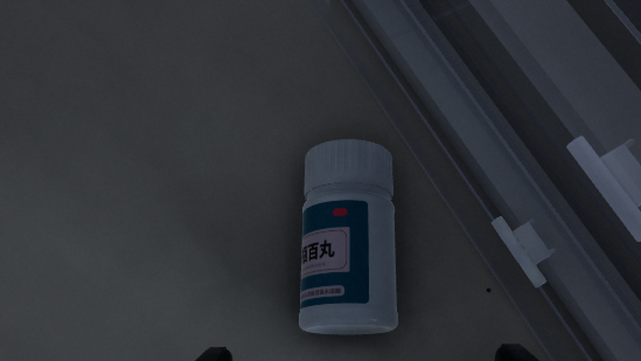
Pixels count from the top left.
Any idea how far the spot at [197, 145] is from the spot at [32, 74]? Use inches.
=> About 3.2 inches.
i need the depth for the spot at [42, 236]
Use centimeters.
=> About 23.2 centimeters.
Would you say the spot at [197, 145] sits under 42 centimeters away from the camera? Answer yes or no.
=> Yes.
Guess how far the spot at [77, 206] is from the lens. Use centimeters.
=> About 23.7 centimeters.
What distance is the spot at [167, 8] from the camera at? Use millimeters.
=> About 275 millimeters.
